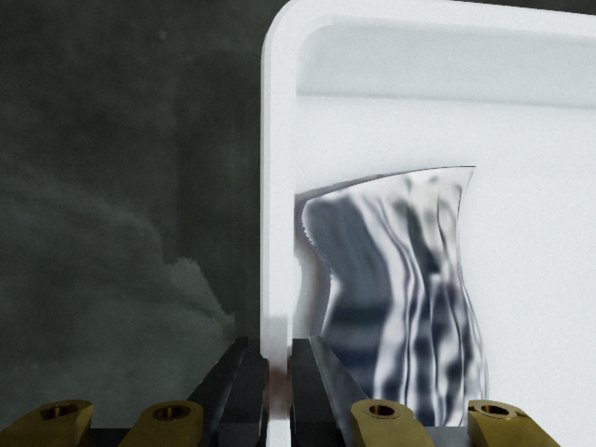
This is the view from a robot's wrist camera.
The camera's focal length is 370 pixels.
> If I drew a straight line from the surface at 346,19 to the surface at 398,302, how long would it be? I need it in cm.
Around 10.9 cm, point to point.
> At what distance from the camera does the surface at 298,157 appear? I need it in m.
It's about 0.157 m away.
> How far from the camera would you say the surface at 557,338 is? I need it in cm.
The surface at 557,338 sits about 21.1 cm away.
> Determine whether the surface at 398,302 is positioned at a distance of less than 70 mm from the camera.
No
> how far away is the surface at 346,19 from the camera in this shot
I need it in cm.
10.1 cm.
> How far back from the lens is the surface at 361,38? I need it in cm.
The surface at 361,38 sits about 11.0 cm away.
